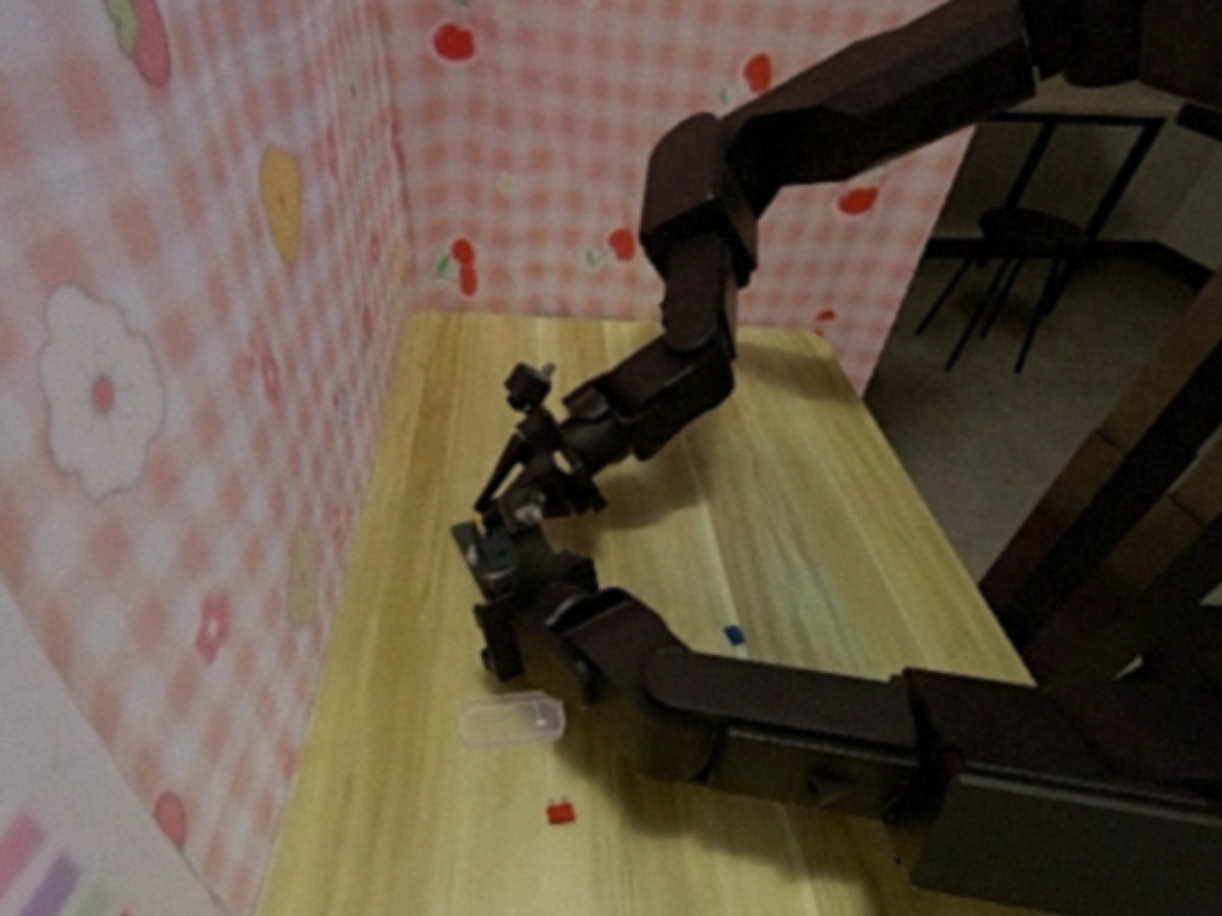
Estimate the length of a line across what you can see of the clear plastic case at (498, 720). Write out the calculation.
Physical size: about 7.9 cm
Edge pixels: (461, 725), (564, 714)
Apparent size = sqrt((564 - 461)^2 + (725 - 714)^2) = 104 px
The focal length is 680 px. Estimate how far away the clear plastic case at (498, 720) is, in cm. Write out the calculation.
Distance = focal length * physical size / apparent size = 680 * 7.9 / 104 = 51.7 cm
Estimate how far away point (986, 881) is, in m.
0.351
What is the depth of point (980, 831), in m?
0.340
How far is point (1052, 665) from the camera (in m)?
0.708
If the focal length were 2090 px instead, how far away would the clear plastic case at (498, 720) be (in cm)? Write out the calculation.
Distance = focal length * physical size / apparent size = 2090 * 7.9 / 104 = 158.8 cm
